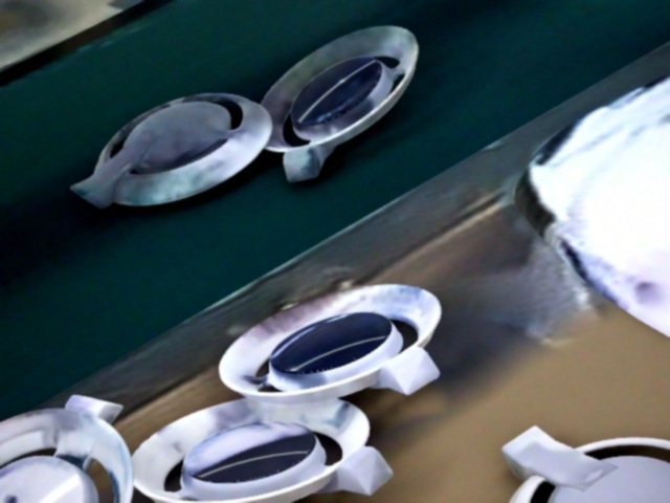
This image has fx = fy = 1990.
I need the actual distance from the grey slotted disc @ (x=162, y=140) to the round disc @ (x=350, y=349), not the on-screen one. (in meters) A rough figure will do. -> 0.3 metres.
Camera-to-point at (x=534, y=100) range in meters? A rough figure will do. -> 1.4 metres.
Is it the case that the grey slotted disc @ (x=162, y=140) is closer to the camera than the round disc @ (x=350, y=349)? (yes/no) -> No.
